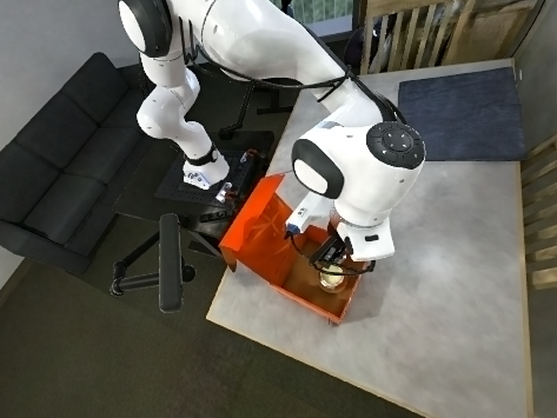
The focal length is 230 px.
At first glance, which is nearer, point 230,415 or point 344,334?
point 344,334

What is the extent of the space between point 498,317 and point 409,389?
0.864ft

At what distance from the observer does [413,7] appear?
1267 millimetres

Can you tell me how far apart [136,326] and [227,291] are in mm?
1308

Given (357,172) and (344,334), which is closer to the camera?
(357,172)

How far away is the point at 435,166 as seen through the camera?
83.9 centimetres

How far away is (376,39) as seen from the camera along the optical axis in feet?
5.811

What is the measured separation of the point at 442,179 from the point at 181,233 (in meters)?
1.731

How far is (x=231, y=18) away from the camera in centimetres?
33.3

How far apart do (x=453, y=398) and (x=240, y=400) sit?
1080 mm

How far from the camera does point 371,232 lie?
39.9cm

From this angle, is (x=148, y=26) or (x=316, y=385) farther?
(x=316, y=385)

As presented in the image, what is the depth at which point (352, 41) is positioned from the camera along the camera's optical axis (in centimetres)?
181.3

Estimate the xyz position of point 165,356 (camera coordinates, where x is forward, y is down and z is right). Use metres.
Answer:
(1.318, 0.992, -0.766)

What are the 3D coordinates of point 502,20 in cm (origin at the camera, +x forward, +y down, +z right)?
(130.5, -82.9, 97.4)

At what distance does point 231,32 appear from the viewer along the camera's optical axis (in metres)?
0.338

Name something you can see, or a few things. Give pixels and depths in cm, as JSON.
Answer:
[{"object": "dark blue cloth", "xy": [476, 114], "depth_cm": 91.4}]

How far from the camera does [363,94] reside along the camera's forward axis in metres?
0.406
